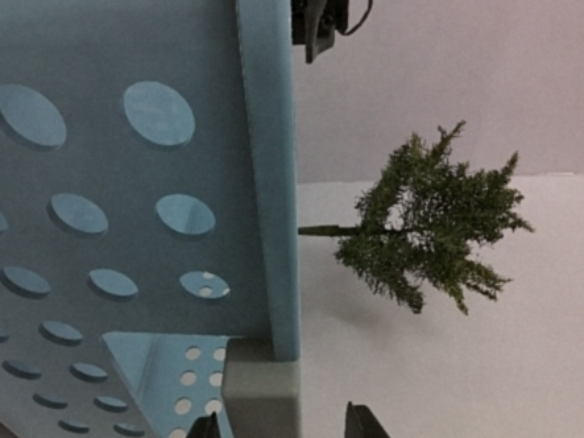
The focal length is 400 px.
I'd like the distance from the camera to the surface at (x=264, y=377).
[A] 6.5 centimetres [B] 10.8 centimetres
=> [A]
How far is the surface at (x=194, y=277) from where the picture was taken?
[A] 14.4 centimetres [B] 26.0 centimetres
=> [B]
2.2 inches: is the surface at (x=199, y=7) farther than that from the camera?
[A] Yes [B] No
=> [B]
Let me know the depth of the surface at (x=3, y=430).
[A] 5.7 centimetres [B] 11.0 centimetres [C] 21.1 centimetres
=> [B]
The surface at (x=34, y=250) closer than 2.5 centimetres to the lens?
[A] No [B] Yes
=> [A]
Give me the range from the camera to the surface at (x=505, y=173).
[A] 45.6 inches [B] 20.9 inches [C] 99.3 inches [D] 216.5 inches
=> [B]
